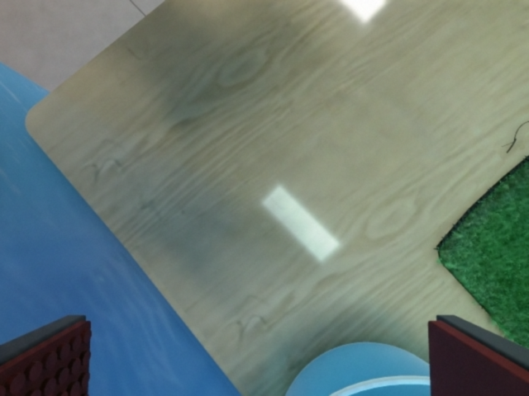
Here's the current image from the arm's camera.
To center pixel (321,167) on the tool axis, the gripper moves 5.6 cm to the right and 8.6 cm up.
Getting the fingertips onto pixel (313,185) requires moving 4.9 cm to the right, 6.8 cm up and 18.1 cm forward.
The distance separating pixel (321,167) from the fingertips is 20.8 cm.
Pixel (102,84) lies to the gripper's left.
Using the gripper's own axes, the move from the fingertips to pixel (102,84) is 16.1 cm to the left, 17.0 cm up and 18.2 cm forward.
